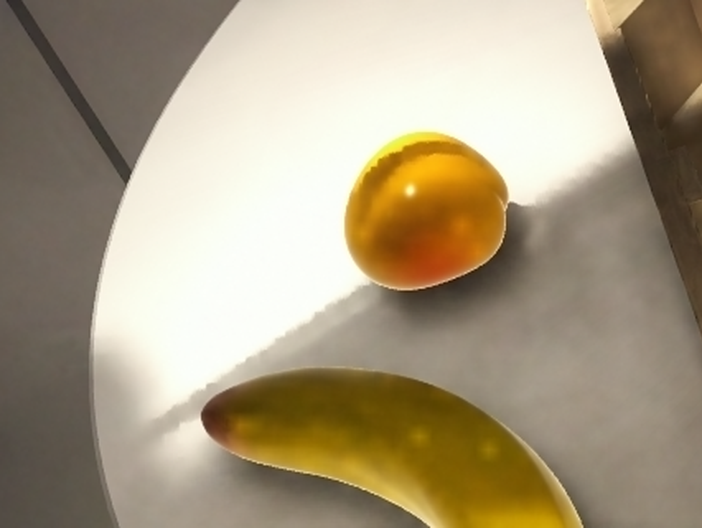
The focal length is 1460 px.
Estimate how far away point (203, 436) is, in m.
0.52
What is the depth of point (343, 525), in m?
0.46
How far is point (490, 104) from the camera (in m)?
0.62
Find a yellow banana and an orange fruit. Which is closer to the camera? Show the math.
Yellow banana: at (429, 469), depth ≈ 40.4 cm
Orange fruit: at (421, 236), depth ≈ 50.1 cm
Depths: 40.4 < 50.1
Closer: yellow banana
